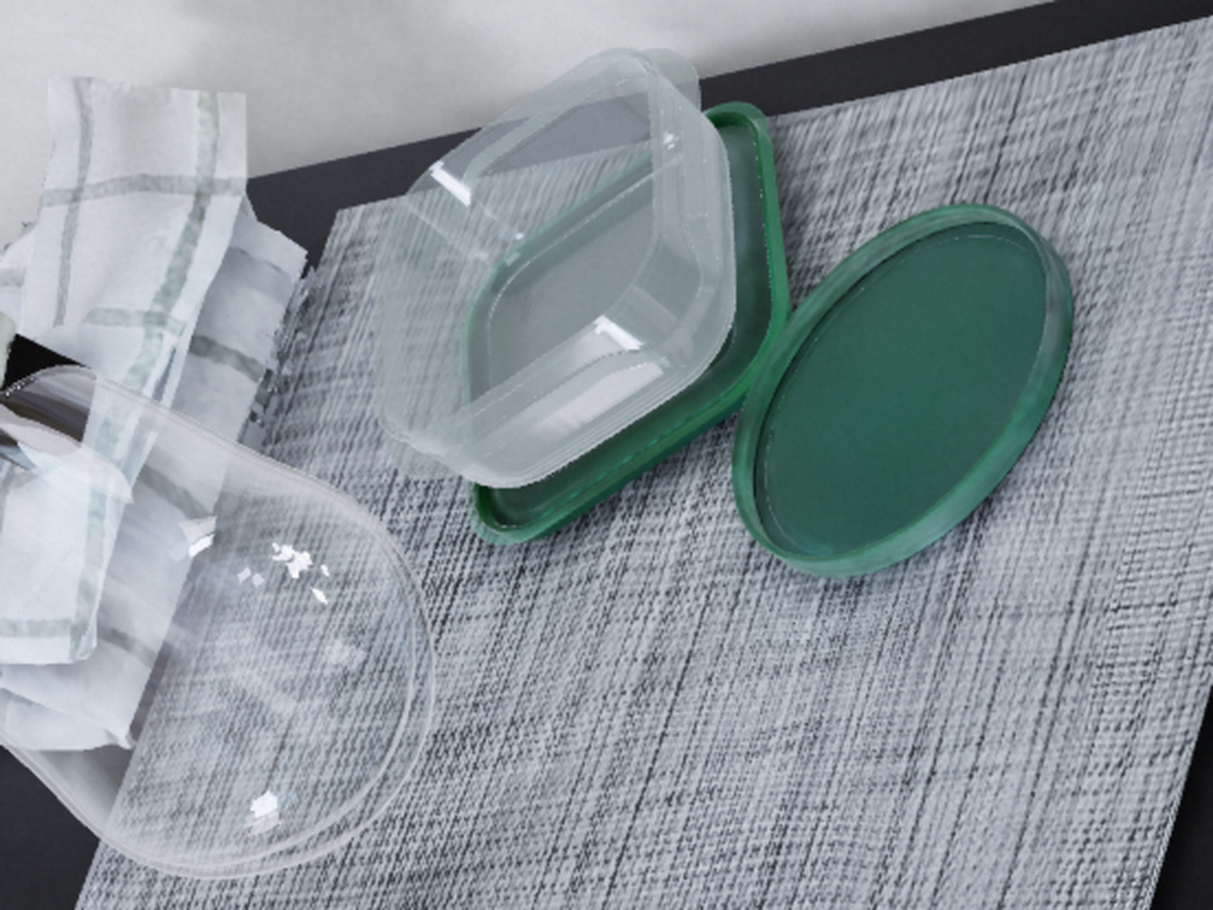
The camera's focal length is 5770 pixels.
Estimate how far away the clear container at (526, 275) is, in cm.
124.4
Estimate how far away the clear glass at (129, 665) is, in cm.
121.4
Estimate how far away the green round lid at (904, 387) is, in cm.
117.9
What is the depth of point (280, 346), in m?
1.363
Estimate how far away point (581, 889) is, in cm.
117.6
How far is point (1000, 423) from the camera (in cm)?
114.9
